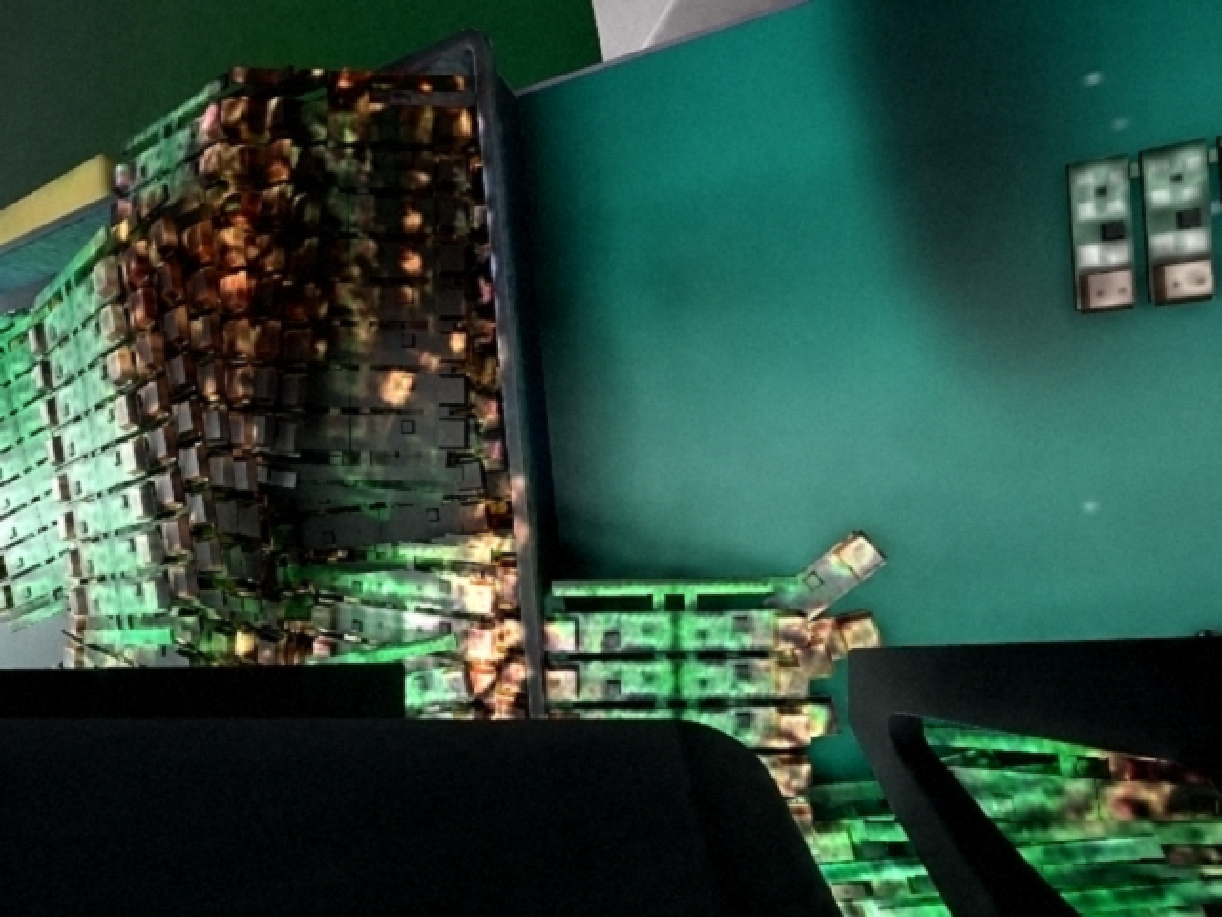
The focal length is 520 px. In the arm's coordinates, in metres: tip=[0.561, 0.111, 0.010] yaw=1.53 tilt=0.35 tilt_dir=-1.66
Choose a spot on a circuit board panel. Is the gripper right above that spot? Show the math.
Circuit board panel: pixel (587, 686)
Where the gripper would land: (666, 638)
Error right in the picture ≈ -0.019 m
Error up in the picture ≈ -0.012 m
Picture right, in the arm's axes = (cos(yaw), sin(yaw)) = (cos(1.53), sin(1.53)) = (0.041, 0.999)
Picture up, in the arm's axes = (-sin(yaw), cos(yaw)) = (-0.999, 0.041)
Move = error right × picture right + error up × picture up = -0.019 × (0.041, 0.999) + (-0.012) × (-0.999, 0.041) = (0.011, -0.019) m
New position = tip + move = (0.561, 0.111) + (0.011, -0.019) = (0.572, 0.092) m
Length of the move = √(0.011² + (-0.019)²) = 0.022 m
Lined up (within 0.02 m)? 0.022 ≥ 0.02, so no
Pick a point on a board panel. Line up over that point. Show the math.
Board panel: pixel (77, 560)
Where the gripper would land: (666, 638)
Error right in the picture ≈ -0.177 m
Error up in the picture ≈ 0.015 m
Picture right, in the arm's axes = (cos(yaw), sin(yaw)) = (cos(1.53), sin(1.53)) = (0.041, 0.999)
Picture up, in the arm's axes = (-sin(yaw), cos(yaw)) = (-0.999, 0.041)
Move = error right × picture right + error up × picture up = -0.177 × (0.041, 0.999) + 0.015 × (-0.999, 0.041) = (-0.022, -0.176) m
New position = tip + move = (0.561, 0.111) + (-0.022, -0.176) = (0.539, -0.065) m
Length of the move = √((-0.022)² + (-0.176)²) = 0.177 m
Lined up before moving (within 0.02 m)? 0.177 ≥ 0.02, so no
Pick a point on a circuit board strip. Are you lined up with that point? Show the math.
Circuit board strip: pixel (1112, 266)
Where the gripper would land: (666, 638)
Error right in the picture ≈ 0.094 m
Error up in the picture ≈ 0.086 m
Picture right, in the arm's axes = (cos(yaw), sin(yaw)) = (cos(1.53), sin(1.53)) = (0.041, 0.999)
Picture up, in the arm's axes = (-sin(yaw), cos(yaw)) = (-0.999, 0.041)
Move = error right × picture right + error up × picture up = 0.094 × (0.041, 0.999) + 0.086 × (-0.999, 0.041) = (-0.082, 0.097) m
New position = tip + move = (0.561, 0.111) + (-0.082, 0.097) = (0.479, 0.208) m
Length of the move = √((-0.082)² + 0.097²) = 0.127 m
Lined up (within 0.02 m)? 0.127 ≥ 0.02, so no
